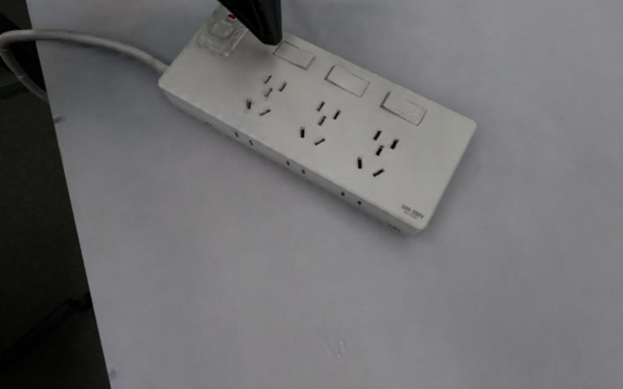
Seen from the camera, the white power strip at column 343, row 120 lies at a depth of 198 mm.
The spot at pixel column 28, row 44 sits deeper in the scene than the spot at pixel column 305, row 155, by 210 mm.
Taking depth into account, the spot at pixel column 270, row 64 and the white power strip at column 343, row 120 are 69 mm apart.
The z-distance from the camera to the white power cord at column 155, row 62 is 224 mm.
